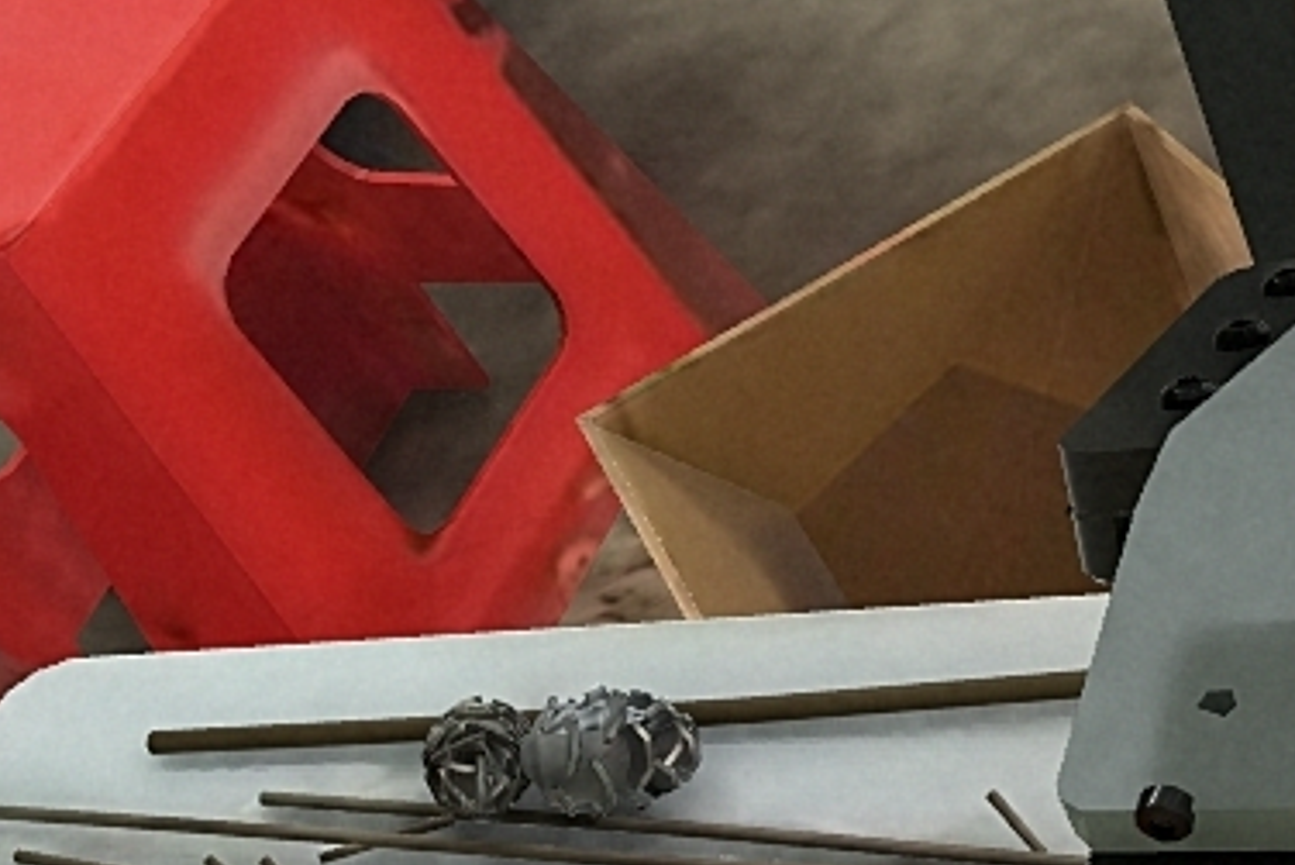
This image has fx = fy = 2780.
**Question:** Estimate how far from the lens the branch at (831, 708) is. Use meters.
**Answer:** roughly 0.474m

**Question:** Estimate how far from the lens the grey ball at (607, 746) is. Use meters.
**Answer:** roughly 0.468m

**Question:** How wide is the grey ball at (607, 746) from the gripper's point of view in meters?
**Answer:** roughly 0.021m

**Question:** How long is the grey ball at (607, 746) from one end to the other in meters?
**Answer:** roughly 0.031m

